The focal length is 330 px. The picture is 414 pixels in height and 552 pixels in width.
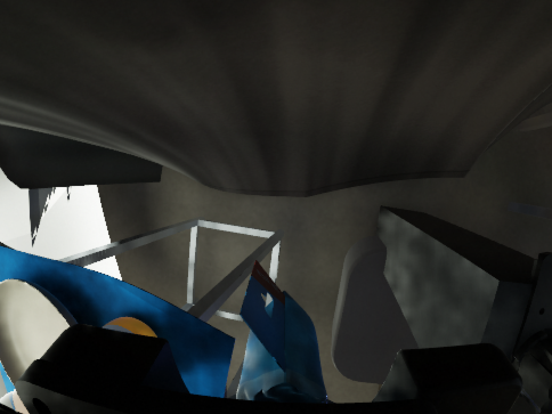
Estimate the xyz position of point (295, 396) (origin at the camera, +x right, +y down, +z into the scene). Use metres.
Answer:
(0.006, 0.062, 0.097)

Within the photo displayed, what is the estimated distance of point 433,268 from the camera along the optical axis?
38.9 cm

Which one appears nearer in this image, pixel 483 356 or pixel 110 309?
pixel 483 356

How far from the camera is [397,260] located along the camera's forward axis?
0.611m

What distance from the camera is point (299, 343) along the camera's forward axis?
0.123 metres

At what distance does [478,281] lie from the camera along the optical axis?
0.256 meters

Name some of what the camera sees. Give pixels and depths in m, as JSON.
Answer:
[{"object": "blue packet", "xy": [276, 342], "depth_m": 0.107}]

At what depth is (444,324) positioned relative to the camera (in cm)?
31.5

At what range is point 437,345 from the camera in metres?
0.319

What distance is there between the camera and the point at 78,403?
3.2 cm

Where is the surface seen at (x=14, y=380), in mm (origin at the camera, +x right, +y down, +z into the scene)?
(-350, 223, 300)

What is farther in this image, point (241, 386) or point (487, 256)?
point (487, 256)

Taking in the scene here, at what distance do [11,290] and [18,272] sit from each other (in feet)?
0.081

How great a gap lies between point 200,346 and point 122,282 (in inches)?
3.54

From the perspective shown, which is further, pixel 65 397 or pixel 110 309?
pixel 110 309

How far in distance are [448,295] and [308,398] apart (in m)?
0.289

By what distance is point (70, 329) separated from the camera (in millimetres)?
46

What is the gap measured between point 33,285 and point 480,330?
1.382 ft
